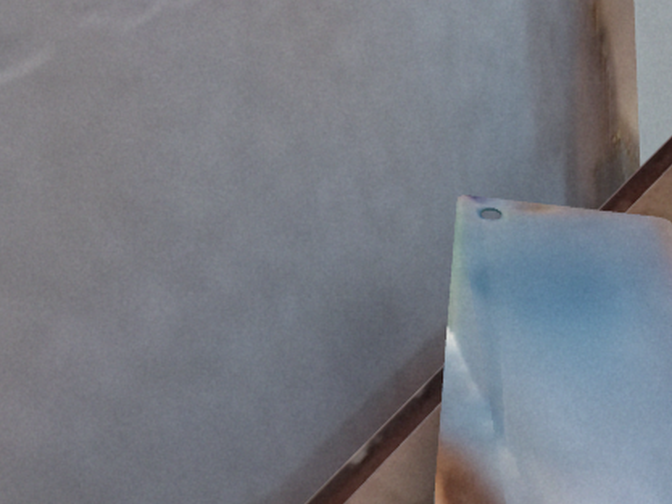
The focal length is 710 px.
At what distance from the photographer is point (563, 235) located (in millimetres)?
281

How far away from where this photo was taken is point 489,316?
244 mm

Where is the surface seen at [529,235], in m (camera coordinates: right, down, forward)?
(0.078, -0.006, 0.281)

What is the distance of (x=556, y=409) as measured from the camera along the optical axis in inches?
8.21

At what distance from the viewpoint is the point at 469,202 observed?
11.91 inches

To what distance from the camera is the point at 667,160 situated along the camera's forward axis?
1.219ft

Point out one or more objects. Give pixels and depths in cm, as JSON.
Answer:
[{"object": "metal cleaver", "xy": [587, 501], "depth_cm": 18.2}]

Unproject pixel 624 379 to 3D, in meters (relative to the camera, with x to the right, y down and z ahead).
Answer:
(0.093, 0.041, 0.217)

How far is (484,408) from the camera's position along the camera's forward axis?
0.211m

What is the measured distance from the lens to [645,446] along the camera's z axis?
0.643ft

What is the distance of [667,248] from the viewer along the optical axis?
272mm
